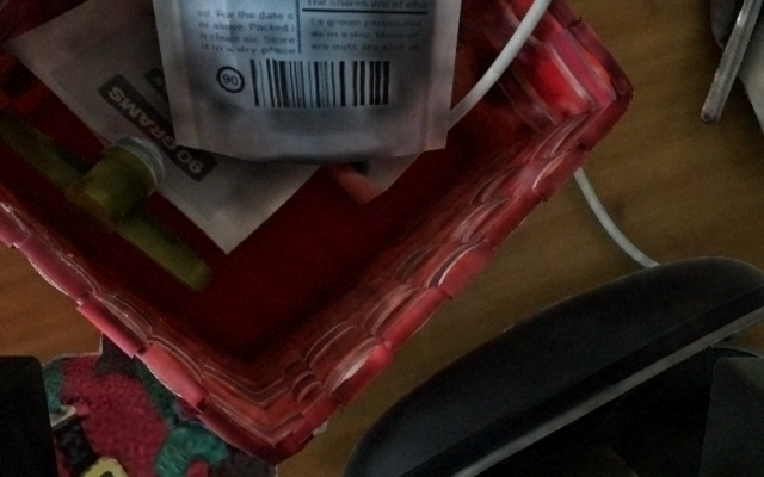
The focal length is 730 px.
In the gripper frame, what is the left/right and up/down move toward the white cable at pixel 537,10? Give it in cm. right: 3.8 and up: 5.6
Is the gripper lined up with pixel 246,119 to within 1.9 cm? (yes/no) no
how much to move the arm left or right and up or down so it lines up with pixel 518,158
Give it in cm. right: 4.0 and up: 1.6
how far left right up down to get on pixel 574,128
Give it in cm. right: 5.3 and up: 2.6
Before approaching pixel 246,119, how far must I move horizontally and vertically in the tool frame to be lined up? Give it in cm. left: 3.4 and up: 2.9
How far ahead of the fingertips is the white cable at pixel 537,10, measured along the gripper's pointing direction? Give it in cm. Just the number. 8.7
